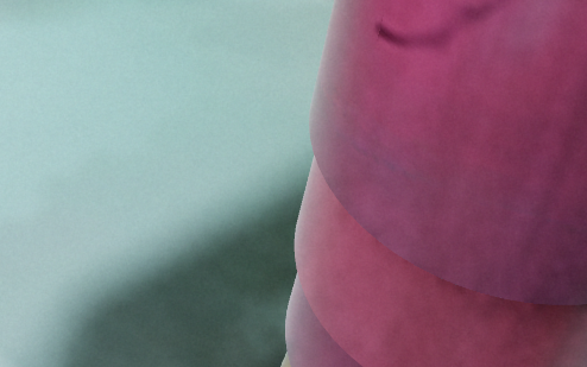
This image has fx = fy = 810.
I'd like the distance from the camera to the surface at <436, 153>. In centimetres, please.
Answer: About 11.7 centimetres.
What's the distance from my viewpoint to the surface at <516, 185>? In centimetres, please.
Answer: About 11.4 centimetres.
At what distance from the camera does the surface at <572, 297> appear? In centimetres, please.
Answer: About 12.8 centimetres.
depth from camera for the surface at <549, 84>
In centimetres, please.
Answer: About 10.2 centimetres.
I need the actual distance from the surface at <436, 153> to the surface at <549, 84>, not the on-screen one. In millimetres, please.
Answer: About 21 millimetres.
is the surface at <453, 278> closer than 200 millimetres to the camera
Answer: Yes.
